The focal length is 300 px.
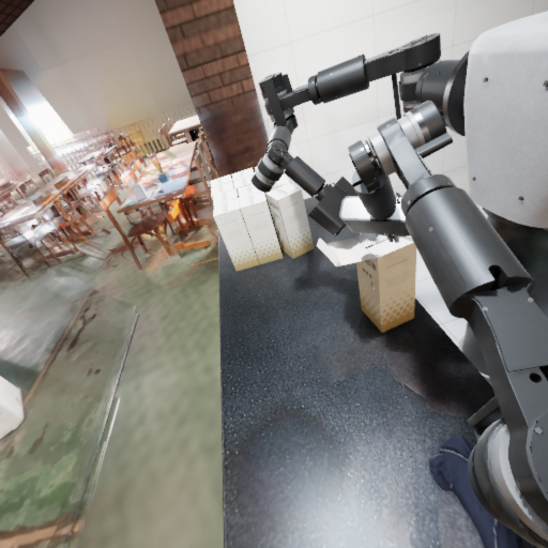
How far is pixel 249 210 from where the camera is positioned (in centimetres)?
106.1

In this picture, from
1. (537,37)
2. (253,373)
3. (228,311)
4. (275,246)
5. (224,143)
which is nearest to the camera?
(537,37)

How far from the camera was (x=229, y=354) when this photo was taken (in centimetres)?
87.7

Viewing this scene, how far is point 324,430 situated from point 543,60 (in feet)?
2.313

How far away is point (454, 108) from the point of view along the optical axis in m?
0.610

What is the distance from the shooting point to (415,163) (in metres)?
0.317

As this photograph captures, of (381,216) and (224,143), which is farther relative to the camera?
(224,143)

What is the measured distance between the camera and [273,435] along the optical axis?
665 mm

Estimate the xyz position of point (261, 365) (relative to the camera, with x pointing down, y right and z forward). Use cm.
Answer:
(24.9, -3.4, 81.8)

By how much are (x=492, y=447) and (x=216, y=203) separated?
1073 millimetres

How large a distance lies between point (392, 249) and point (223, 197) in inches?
28.85

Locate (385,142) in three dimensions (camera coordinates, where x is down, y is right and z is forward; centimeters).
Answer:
(-15.1, 12.9, 34.6)

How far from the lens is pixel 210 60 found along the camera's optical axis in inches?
77.29

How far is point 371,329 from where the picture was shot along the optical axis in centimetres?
81.9

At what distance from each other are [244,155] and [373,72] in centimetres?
167.4

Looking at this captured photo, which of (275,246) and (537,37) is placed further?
(275,246)

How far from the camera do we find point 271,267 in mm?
1168

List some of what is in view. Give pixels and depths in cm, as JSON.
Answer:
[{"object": "closed gift box", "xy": [298, 243], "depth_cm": 114.8}]
